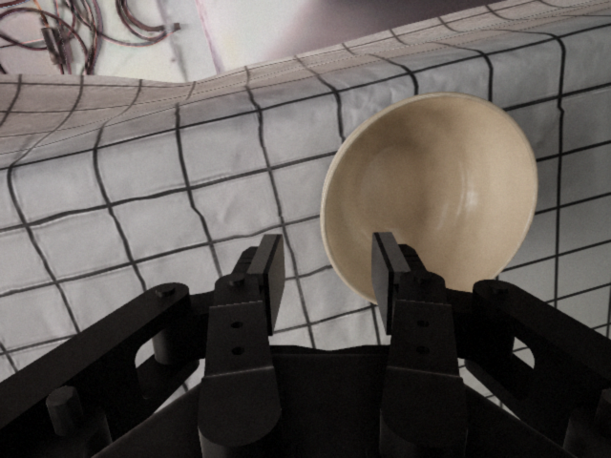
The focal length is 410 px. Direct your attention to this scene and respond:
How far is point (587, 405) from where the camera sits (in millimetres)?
78

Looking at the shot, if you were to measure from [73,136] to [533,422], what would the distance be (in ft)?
0.928

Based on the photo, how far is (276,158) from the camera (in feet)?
0.794

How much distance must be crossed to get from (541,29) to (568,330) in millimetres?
260

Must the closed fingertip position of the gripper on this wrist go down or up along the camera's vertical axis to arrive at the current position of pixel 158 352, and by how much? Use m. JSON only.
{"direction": "down", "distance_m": 0.021}

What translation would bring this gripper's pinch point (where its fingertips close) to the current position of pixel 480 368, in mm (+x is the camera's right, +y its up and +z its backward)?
(38, -24, 47)

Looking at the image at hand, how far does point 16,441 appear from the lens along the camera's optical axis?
0.070 meters

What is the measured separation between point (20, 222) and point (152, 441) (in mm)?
218

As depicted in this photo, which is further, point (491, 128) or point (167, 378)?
point (491, 128)

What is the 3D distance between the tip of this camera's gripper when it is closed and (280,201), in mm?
104

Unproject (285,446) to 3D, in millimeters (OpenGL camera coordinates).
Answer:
(-3, -33, -63)

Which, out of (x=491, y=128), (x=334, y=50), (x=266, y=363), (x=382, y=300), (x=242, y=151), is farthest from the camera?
(x=334, y=50)

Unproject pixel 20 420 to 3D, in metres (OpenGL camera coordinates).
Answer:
(-0.049, -0.033, -0.071)

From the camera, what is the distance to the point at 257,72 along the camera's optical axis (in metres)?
0.362

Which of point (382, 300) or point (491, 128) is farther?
point (491, 128)

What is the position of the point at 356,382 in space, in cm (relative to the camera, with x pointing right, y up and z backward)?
(1.0, -2.9, -7.7)

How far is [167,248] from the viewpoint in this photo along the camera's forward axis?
0.250m

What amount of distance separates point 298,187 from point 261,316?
16.8 cm

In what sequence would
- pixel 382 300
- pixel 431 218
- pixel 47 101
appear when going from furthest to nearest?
1. pixel 47 101
2. pixel 431 218
3. pixel 382 300

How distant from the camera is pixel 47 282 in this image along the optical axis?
24.5 centimetres

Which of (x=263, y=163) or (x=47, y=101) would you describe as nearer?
(x=263, y=163)

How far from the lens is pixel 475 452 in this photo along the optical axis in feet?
0.202

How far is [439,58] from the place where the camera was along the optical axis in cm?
25.2

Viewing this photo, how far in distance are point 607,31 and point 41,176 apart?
13.56 inches

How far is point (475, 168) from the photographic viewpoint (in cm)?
24.2

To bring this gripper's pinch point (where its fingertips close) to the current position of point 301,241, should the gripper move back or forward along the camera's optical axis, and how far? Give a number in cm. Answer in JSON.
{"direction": "forward", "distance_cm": 10.9}

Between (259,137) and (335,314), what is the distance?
132 mm
